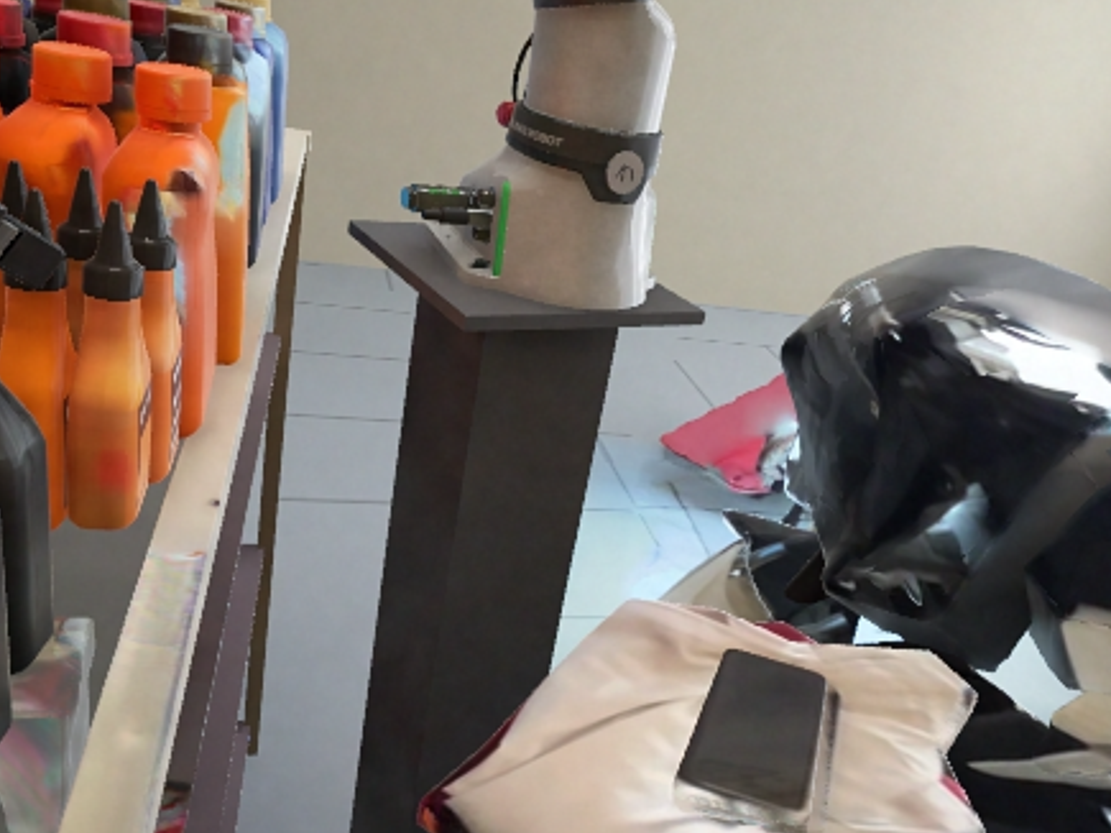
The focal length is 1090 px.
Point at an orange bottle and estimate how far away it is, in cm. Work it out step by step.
Pixel: (100, 463)
Opposite edges: (108, 202), (108, 530)
Size in pixels = 530 - 202 = 328 px
Actual size ≈ 15.8 cm
Distance from the camera = focal length * actual size / size in pixels = 1090 * 15.8 / 328 = 52.5 cm
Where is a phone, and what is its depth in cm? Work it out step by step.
Pixel: (731, 734)
Opposite edges: (697, 721), (818, 751)
Size in pixels = sqrt((818 - 697)^2 + (751 - 721)^2) = 125 px
Actual size ≈ 7.7 cm
Distance from the camera = focal length * actual size / size in pixels = 1090 * 7.7 / 125 = 67.1 cm
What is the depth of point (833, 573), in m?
1.397
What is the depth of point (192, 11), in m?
0.765
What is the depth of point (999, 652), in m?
1.540
